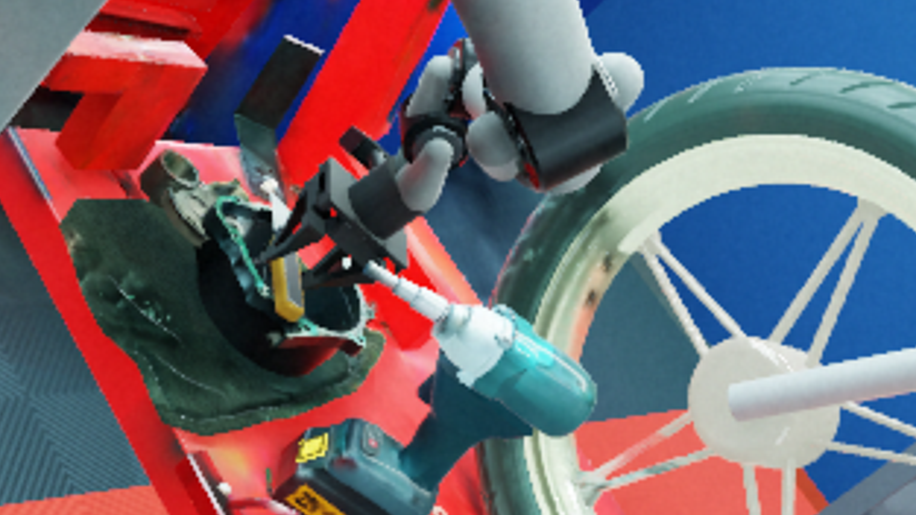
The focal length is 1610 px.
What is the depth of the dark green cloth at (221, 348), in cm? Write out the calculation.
Physical span: about 26.4 cm
Endpoints: (73, 264), (323, 406)
Span in the image = sqrt((323 - 73)^2 + (406 - 264)^2) = 288 px
Distance = focal length * physical span / span in the image = 1610 * 26.4 / 288 = 147.6 cm
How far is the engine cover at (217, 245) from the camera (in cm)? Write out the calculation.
Physical span: about 23.8 cm
Endpoints: (139, 175), (333, 350)
Span in the image = sqrt((333 - 139)^2 + (350 - 175)^2) = 261 px
Distance = focal length * physical span / span in the image = 1610 * 23.8 / 261 = 146.8 cm
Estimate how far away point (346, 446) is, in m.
1.319
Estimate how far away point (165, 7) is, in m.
2.711
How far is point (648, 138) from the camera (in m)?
1.463
